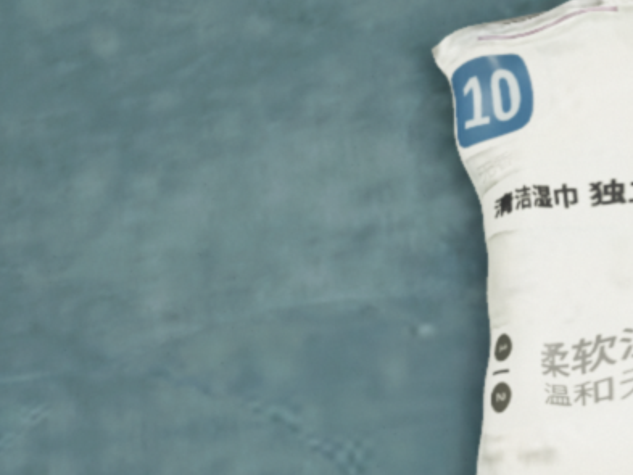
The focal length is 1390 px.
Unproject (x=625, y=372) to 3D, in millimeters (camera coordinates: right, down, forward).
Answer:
(101, 44, 447)

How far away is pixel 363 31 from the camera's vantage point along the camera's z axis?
54.2 centimetres

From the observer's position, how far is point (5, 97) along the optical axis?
1.854 feet

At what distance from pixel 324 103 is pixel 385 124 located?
26mm

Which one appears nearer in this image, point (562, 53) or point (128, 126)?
point (562, 53)

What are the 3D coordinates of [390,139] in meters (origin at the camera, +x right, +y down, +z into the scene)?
(0.028, -0.037, 0.528)

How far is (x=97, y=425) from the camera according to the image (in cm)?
52.0

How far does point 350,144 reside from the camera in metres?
0.531

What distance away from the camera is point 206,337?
52.1 centimetres

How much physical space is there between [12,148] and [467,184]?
182 millimetres

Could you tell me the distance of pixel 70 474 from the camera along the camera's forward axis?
0.517 m

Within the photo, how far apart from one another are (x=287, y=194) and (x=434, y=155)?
58 mm

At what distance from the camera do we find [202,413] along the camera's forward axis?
51.3cm

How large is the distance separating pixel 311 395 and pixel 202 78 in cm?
13.5

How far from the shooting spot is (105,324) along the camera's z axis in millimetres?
530
